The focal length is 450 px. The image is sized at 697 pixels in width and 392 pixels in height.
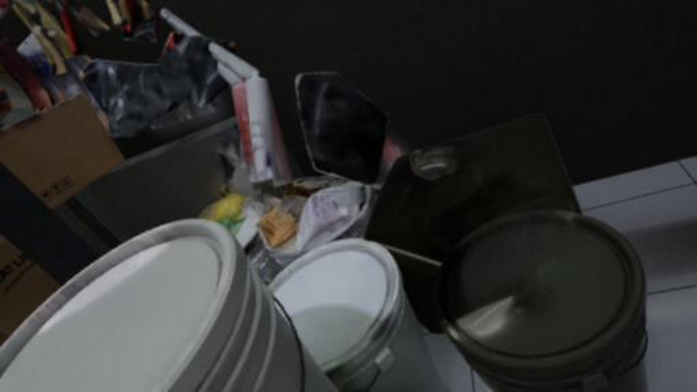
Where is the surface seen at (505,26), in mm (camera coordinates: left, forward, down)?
(-372, 1076, -401)

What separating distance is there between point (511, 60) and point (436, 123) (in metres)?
0.249

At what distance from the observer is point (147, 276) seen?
0.472 metres

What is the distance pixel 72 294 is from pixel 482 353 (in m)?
0.524

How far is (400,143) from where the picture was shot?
4.335 feet

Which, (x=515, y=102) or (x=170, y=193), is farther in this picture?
(x=170, y=193)

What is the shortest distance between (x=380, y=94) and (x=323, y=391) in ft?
2.924

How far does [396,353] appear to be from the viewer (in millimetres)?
797

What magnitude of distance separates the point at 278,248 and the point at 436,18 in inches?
26.30

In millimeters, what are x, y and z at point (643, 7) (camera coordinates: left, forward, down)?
(-652, 1006, -417)

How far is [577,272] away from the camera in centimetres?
66.9

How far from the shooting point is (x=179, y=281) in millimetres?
437

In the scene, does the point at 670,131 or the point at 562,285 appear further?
the point at 670,131

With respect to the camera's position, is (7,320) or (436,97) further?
(436,97)

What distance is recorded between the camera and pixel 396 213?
961 millimetres

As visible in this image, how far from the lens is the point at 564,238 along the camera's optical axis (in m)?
0.728

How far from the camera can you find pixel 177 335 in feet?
1.214

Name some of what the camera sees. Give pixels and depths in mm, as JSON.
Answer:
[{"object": "dark pail", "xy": [512, 300], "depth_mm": 684}, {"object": "orange-brown packet", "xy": [277, 219], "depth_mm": 1089}, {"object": "yellow bag", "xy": [226, 206], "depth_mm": 1271}]
